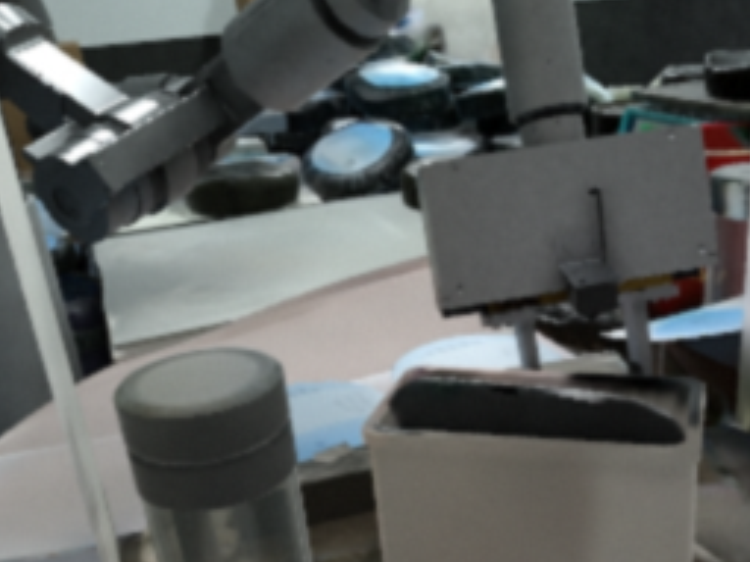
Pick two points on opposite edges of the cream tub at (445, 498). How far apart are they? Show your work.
Physical size ≈ 16.3 cm
Opposite edges: (374, 480), (696, 503)
Apparent size = sqrt((696 - 374)^2 + (503 - 480)^2) = 323 px
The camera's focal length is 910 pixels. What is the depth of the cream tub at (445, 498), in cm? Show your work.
Depth = focal length * physical size / apparent size = 910 * 16.3 / 323 = 45.9 cm
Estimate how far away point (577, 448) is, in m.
0.435
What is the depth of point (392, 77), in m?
1.706
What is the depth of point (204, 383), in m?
0.404
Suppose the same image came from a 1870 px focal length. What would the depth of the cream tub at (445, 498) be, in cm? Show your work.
Depth = focal length * physical size / apparent size = 1870 * 16.3 / 323 = 94.4 cm
